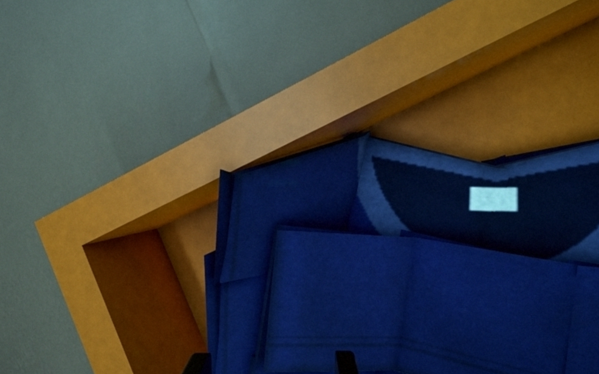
(1) How far off is the spot at (578, 255) from the spot at (324, 17), in inches?
Solution: 7.2
(2) The spot at (5, 20) is how far from the camera, in inches?
Solution: 13.0
(3) Could you estimate how far the spot at (404, 250) is from the camera, in inches?
Solution: 9.3
